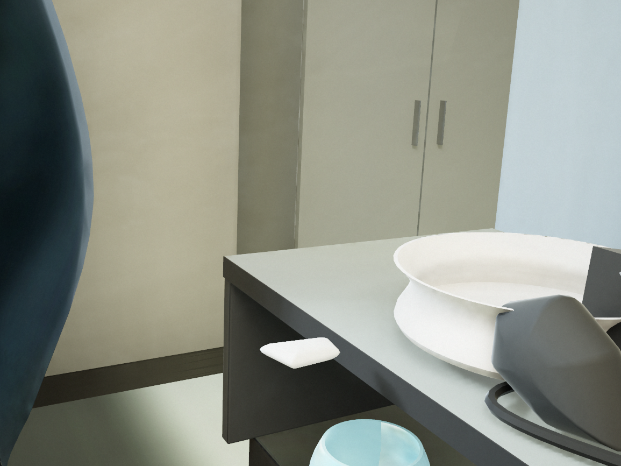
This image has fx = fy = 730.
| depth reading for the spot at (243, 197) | 8 ft |
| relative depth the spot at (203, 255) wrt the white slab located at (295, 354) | 7 ft |
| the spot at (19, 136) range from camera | 2 ft |
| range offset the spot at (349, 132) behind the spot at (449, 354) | 6 ft |
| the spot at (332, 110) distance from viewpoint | 7 ft |
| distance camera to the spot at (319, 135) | 7 ft |
